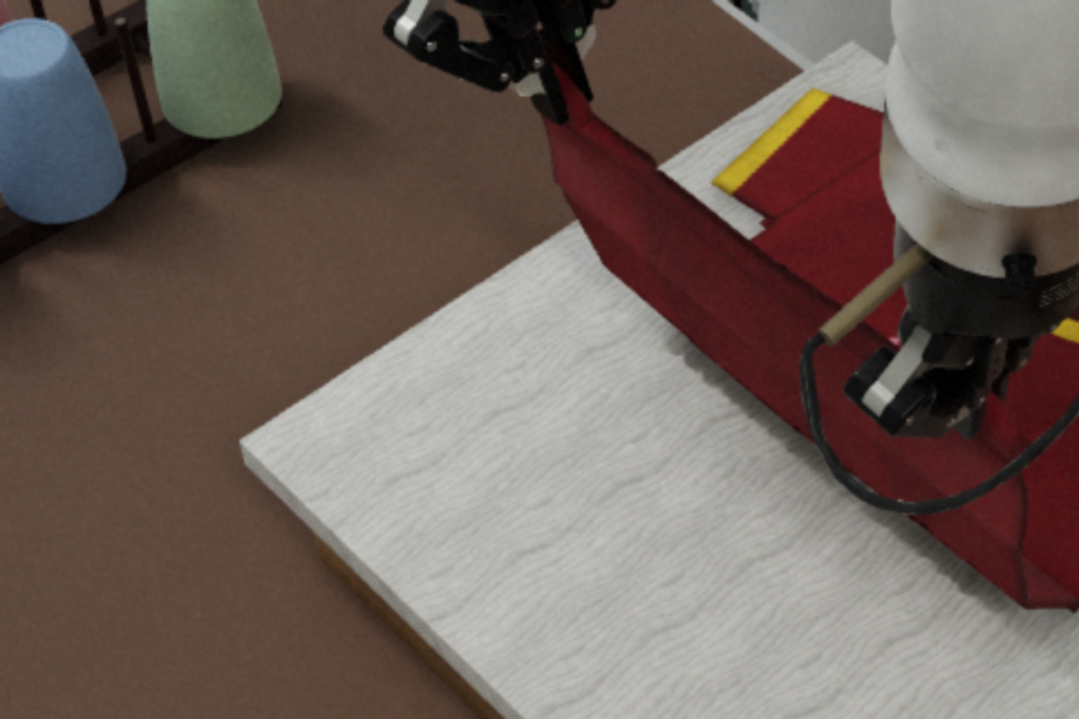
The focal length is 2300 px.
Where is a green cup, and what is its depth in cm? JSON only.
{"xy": [191, 52], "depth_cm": 140.8}
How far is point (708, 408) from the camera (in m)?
1.21
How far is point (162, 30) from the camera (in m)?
1.40
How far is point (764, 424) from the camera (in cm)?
120.3
